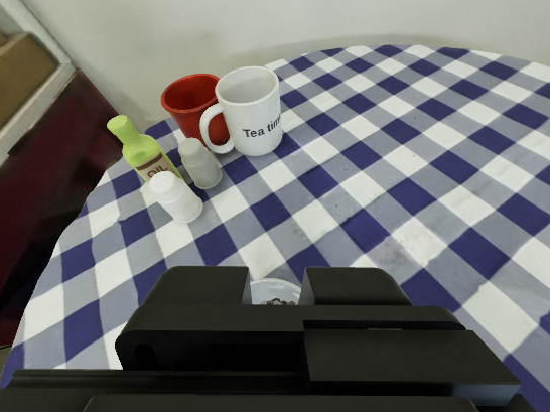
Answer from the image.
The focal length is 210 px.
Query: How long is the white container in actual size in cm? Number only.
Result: 7.7
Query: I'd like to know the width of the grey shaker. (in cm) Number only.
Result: 3.7
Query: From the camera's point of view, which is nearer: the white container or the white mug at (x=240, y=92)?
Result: white container
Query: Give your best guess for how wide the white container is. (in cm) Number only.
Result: 3.6
